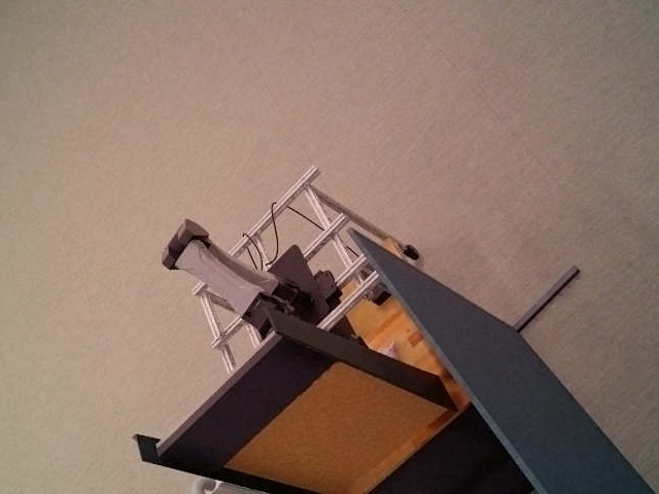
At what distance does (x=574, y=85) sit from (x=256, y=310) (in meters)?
1.292

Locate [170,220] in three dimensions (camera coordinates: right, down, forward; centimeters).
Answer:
(-65.2, -10.8, 363.9)

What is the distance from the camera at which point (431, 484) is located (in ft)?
6.389

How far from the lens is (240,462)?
1.663 m

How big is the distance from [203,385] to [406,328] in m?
1.380

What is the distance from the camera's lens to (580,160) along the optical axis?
2446 millimetres

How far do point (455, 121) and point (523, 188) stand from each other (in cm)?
38.9

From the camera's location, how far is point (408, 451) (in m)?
1.801

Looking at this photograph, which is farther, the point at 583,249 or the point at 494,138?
the point at 494,138

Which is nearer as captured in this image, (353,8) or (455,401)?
(455,401)

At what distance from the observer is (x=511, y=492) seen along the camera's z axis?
2.121 meters

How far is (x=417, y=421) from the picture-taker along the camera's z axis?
1768 mm

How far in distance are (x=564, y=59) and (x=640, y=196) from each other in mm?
551

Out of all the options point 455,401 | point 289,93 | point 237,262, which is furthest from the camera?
point 289,93

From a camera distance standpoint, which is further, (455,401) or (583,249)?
(583,249)

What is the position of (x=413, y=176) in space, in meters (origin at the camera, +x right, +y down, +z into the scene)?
(0.270, -0.227, 2.838)

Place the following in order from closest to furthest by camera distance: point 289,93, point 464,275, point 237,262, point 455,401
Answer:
point 455,401 → point 237,262 → point 464,275 → point 289,93

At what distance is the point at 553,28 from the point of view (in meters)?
2.688

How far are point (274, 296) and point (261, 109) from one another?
72.64 inches

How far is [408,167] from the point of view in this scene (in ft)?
9.411

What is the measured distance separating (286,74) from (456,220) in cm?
117.2

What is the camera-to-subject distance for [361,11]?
10.935 ft

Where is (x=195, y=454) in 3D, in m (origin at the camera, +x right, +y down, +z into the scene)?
(-0.236, 0.365, 1.561)
